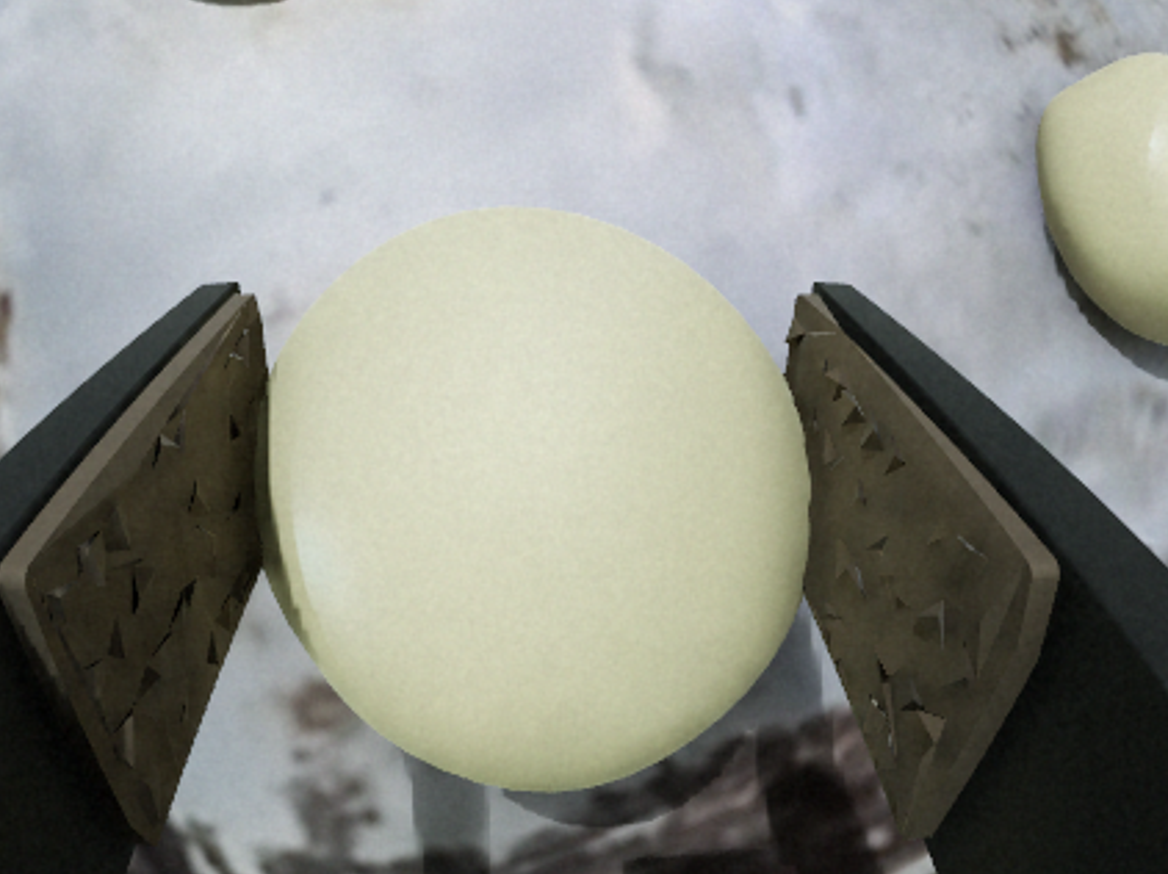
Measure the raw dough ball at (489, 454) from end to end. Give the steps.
Actual size ≈ 5.2 cm
Edges: (325, 290), (735, 700)
Apparent size = √((735 - 325)² + (700 - 290)²) = 580 px
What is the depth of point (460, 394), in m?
0.062
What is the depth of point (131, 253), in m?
0.136
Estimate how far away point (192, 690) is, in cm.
5.8
